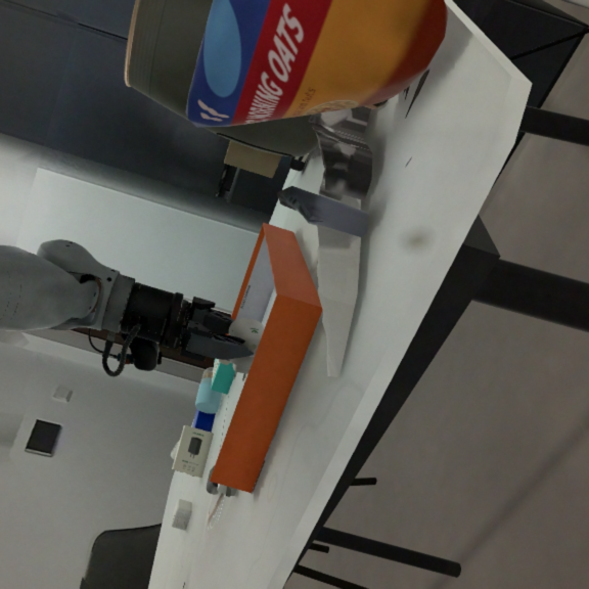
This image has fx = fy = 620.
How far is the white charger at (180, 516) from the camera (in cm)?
104.8
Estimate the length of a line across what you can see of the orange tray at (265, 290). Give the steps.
Actual size ≈ 29.4 cm
Opposite edges: (219, 483), (299, 247)
Size in pixels = √((299 − 219)² + (483 − 247)²) = 249 px
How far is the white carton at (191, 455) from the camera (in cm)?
102.4
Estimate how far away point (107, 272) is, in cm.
79.9
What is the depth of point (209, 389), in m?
1.119
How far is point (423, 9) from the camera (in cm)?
42.8
